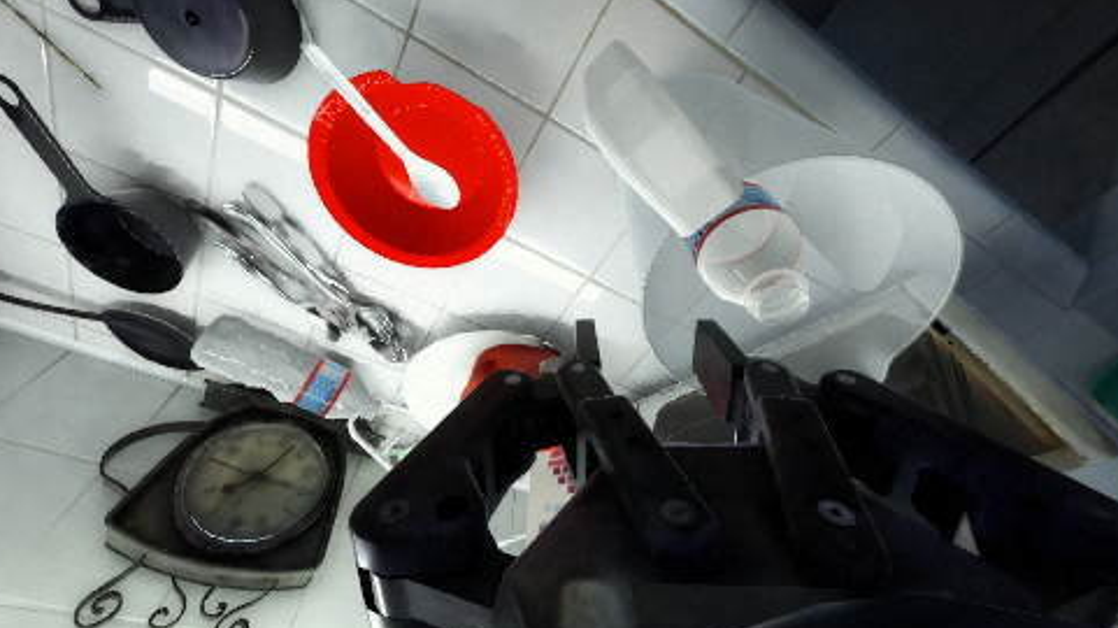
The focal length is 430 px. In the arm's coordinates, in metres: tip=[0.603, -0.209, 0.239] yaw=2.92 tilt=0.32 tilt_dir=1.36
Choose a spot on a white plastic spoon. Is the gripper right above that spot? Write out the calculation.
White plastic spoon: pixel (428, 187)
Spot straight below the gripper: (601, 151)
Gap right in the image ≈ -0.144 m
Gap up in the image ≈ -0.025 m
Image right, in the arm's axes = (cos(yaw), sin(yaw)) = (cos(2.92), sin(2.92)) = (-0.976, 0.220)
Image up, in the arm's axes = (-sin(yaw), cos(yaw)) = (-0.220, -0.976)
Move = gap right · image right + gap up · image up = -0.144 · (-0.976, 0.220) + (-0.025) · (-0.220, -0.976) = (0.146, -0.007) m
New position = tip + move = (0.603, -0.209) + (0.146, -0.007) = (0.749, -0.216) m
Distance to move = √(0.146² + (-0.007)²) = 0.146 m
Lined up (within 0.02 m)? 0.146 ≥ 0.02, so no
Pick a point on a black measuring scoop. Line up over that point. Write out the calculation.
Black measuring scoop: pixel (249, 29)
Spot straight below the gripper: (601, 151)
Gap right in the image ≈ -0.226 m
Gap up in the image ≈ 0.092 m
Image right, in the arm's axes = (cos(yaw), sin(yaw)) = (cos(2.92), sin(2.92)) = (-0.976, 0.220)
Image up, in the arm's axes = (-sin(yaw), cos(yaw)) = (-0.220, -0.976)
Move = gap right · image right + gap up · image up = -0.226 · (-0.976, 0.220) + 0.092 · (-0.220, -0.976) = (0.200, -0.140) m
New position = tip + move = (0.603, -0.209) + (0.200, -0.140) = (0.803, -0.349) m
Distance to move = √(0.200² + (-0.140)²) = 0.244 m
Lined up already (within 0.02 m)? 0.244 ≥ 0.02, so no
